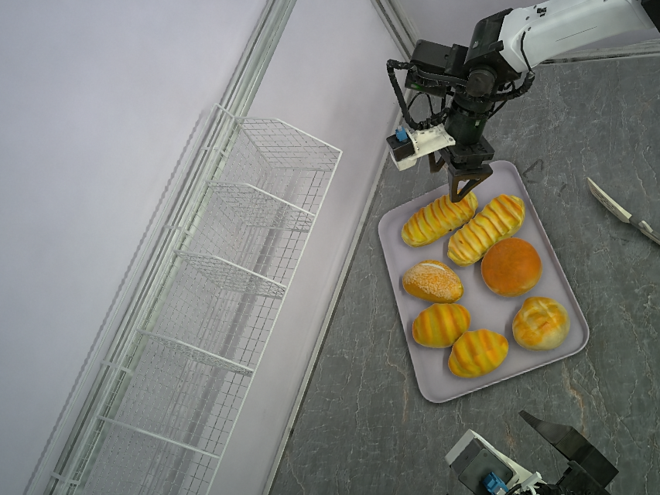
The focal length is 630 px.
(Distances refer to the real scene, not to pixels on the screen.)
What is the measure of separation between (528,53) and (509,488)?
520 millimetres

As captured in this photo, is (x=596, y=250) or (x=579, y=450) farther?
(x=596, y=250)

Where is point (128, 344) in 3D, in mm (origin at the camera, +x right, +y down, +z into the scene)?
(-247, 120, 790)

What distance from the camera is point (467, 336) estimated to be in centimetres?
93.9

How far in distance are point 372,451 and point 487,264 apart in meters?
0.344

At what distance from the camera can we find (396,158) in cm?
91.0

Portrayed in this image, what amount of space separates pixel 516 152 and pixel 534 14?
0.402m

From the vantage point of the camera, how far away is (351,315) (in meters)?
1.124

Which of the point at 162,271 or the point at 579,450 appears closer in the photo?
the point at 579,450

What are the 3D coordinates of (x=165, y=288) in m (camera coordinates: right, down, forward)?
(-0.213, 0.053, 0.834)

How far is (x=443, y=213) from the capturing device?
1.079 meters

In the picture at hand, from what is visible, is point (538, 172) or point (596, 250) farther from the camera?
point (538, 172)

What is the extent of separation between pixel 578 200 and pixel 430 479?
49.5 centimetres

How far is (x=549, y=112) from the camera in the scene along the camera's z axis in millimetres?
1116

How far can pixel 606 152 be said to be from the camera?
1.023 metres

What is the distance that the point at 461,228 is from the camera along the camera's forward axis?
1.063 m

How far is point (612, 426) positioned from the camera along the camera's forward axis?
2.733 feet
